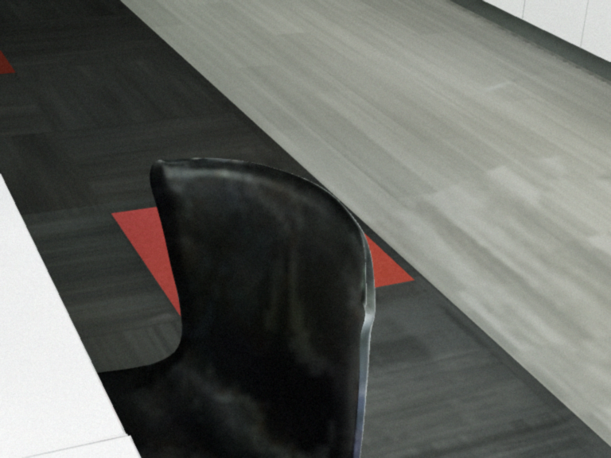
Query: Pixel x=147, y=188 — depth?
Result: 3.27 m
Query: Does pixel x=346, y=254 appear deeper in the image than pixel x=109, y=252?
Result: no
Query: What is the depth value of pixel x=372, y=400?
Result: 2.38 m
